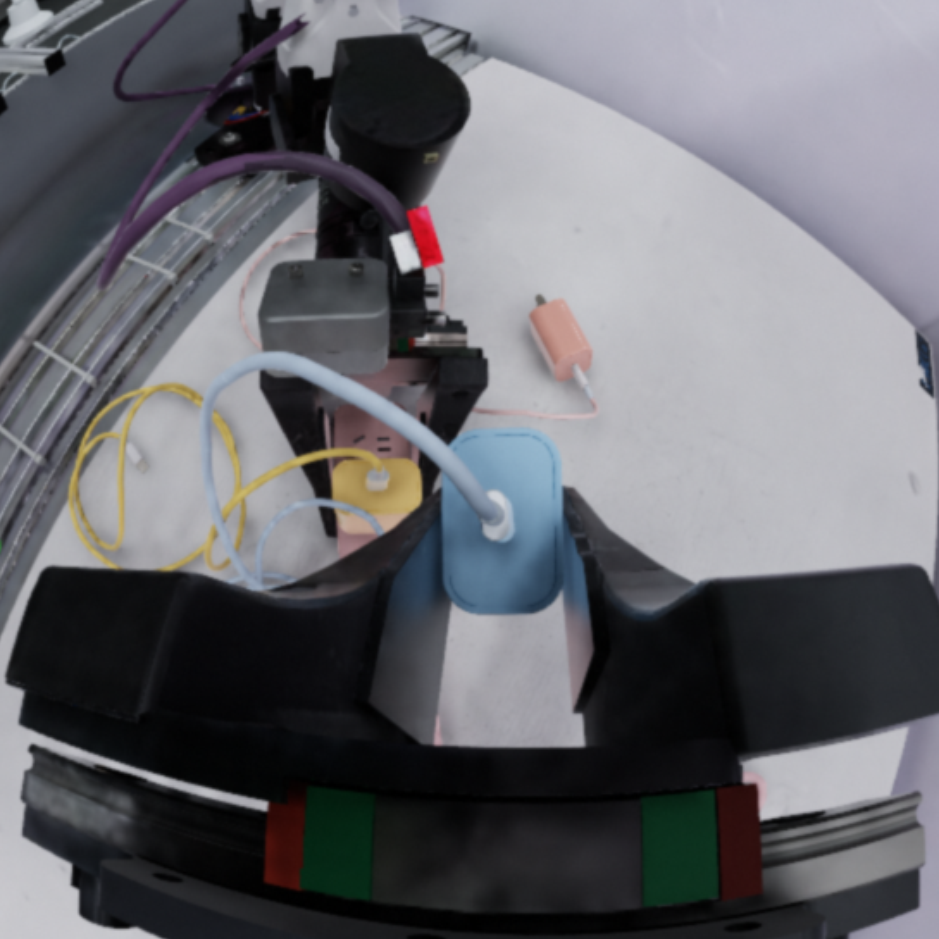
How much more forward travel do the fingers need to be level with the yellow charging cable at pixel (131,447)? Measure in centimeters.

9.2 centimeters from the fingertips.

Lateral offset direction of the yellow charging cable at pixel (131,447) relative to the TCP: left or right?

Left, judging by the image.

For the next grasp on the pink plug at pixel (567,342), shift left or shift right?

It's right for the pink plug at pixel (567,342).

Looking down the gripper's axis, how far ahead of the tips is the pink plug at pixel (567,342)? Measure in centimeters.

I'd say 18.4 centimeters.

